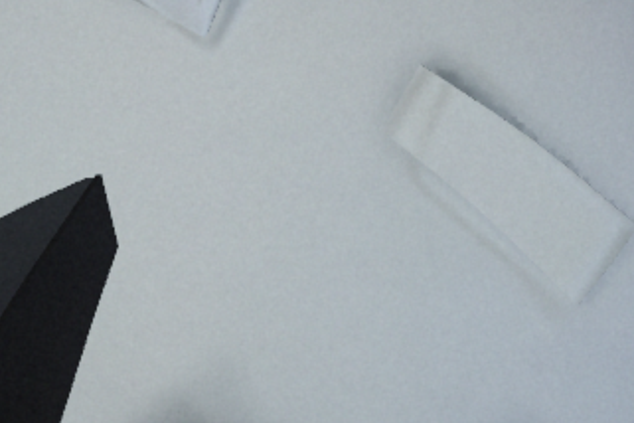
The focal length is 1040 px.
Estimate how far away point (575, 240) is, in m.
0.27
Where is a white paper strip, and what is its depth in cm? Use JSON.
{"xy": [565, 216], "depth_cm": 26.5}
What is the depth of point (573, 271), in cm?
26.6
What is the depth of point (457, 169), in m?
0.28
